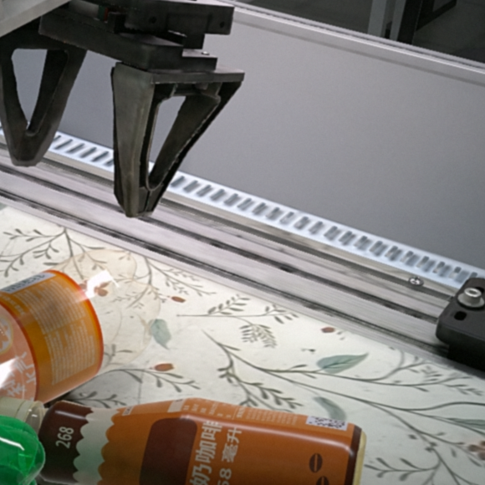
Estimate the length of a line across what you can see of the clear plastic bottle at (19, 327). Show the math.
Physical size ≈ 5.7 cm
Edge pixels: (4, 287), (48, 401)
Size in the image = √((48 − 4)² + (401 − 287)²) = 122 px
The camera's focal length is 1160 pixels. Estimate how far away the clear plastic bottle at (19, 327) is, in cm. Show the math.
Depth = focal length × physical size ÷ size in the image = 1160 × 5.7 ÷ 122 = 54.2 cm
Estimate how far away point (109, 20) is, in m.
0.490
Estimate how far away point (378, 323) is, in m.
0.678
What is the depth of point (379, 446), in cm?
56.8
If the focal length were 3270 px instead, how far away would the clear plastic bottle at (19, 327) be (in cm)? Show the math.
Depth = focal length × physical size ÷ size in the image = 3270 × 5.7 ÷ 122 = 152.8 cm
